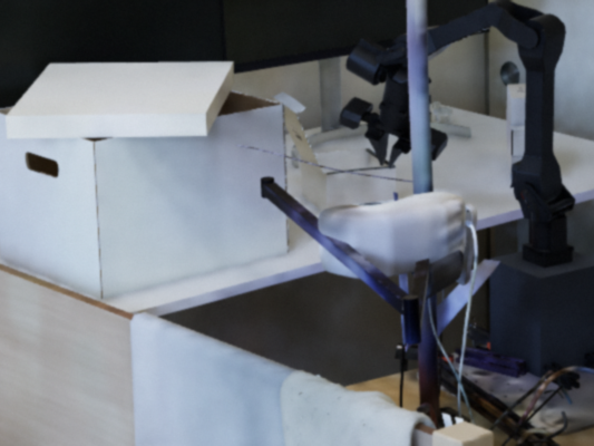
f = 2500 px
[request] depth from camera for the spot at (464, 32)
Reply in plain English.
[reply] About 4.19 m.
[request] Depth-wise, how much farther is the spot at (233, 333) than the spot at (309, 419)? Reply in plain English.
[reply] The spot at (233, 333) sits 1.70 m further back.
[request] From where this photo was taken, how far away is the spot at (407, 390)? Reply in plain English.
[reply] Maybe 4.19 m.
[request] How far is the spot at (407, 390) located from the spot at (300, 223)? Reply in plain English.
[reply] About 0.48 m apart.
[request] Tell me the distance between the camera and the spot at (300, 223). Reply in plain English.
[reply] Somewhere near 3.83 m.
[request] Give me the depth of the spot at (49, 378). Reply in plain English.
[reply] 4.01 m.
